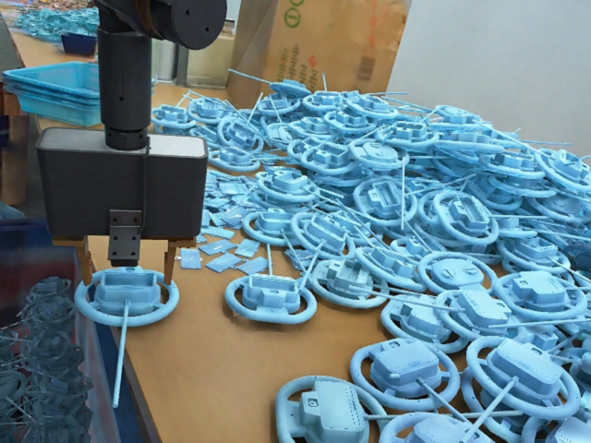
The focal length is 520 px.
- How much farther than the blue wheel housing at [422, 375] is point [4, 125] from the camera?
a. 880 mm b. 1676 mm c. 462 mm
- b.
- How much farther than point [337, 433] is point [383, 41] from the camera?
a. 904 mm b. 1877 mm
- a.
- Please tell me the depth of point [513, 231] as seen from the camera.
a. 213 mm b. 404 mm c. 764 mm d. 113 mm
- c.
- Say the depth of point [561, 434].
a. 233 mm b. 430 mm
- b.
- Distance from point [4, 125] to the blue wheel housing at [422, 375]?
a. 2214 mm b. 886 mm c. 1401 mm d. 3500 mm
- a.
